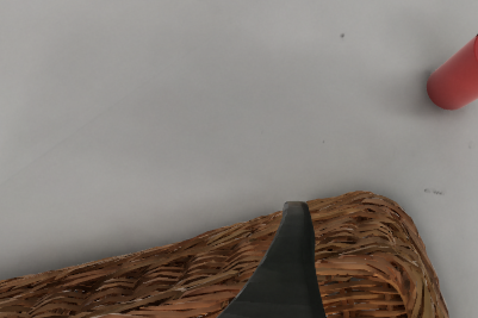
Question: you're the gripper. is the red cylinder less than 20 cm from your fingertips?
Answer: Yes

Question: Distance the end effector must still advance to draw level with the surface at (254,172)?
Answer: 12.0 cm

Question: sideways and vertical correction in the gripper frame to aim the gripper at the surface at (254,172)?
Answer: 5.4 cm to the left / 4.7 cm down

